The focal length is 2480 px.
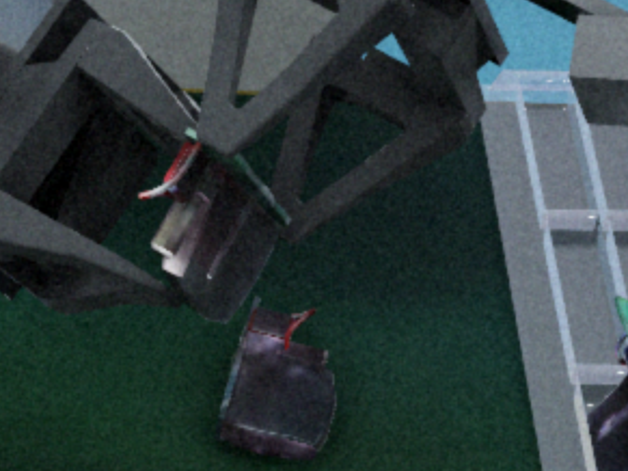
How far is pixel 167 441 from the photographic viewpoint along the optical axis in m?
1.057

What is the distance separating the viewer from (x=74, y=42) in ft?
2.930

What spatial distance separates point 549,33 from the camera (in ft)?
8.162

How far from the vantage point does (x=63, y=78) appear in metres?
0.883

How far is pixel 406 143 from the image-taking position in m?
0.901

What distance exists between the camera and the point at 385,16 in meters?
0.800

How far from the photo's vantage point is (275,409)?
105.2 centimetres

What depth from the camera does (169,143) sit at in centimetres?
91.0

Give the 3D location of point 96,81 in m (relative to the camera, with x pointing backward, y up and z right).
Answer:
(-0.882, 0.055, -0.077)

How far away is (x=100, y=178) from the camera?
915mm
